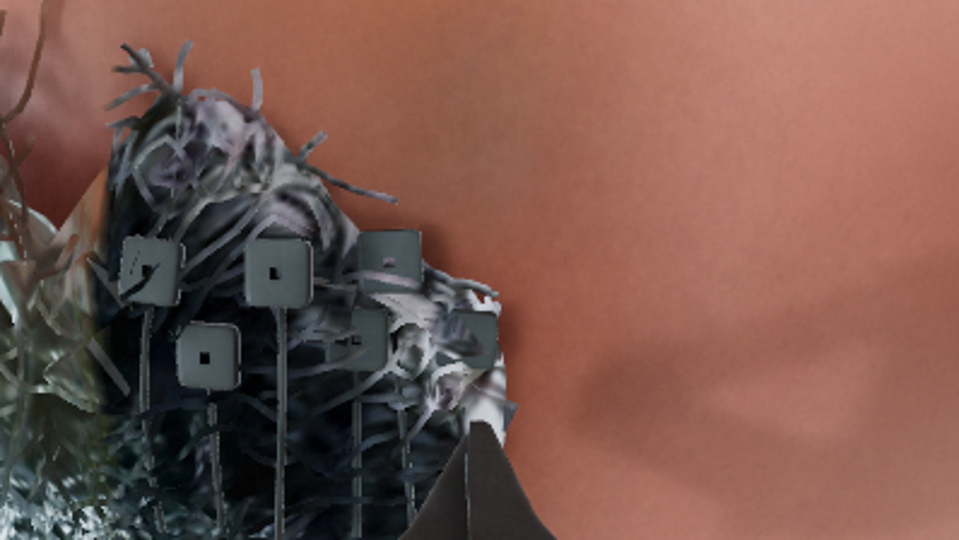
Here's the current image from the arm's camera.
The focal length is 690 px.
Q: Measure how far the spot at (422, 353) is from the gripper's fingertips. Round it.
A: Estimated at 0.02 m.
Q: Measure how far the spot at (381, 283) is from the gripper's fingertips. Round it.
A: Estimated at 0.03 m.
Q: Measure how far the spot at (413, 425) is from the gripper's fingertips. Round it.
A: Estimated at 0.02 m.
